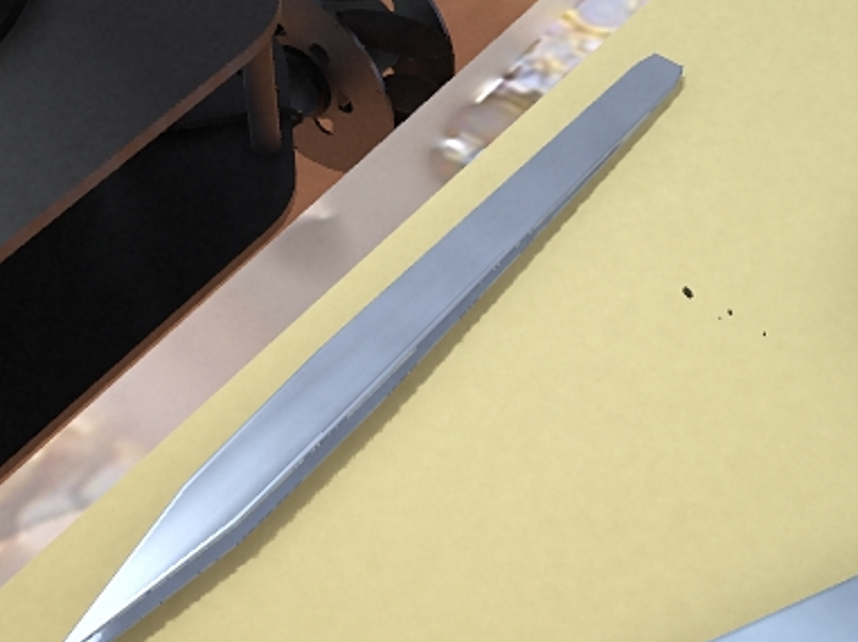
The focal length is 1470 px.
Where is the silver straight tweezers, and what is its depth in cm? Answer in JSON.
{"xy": [557, 176], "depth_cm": 25.1}
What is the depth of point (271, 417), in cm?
22.2
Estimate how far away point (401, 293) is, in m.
0.236
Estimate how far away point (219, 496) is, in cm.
21.4
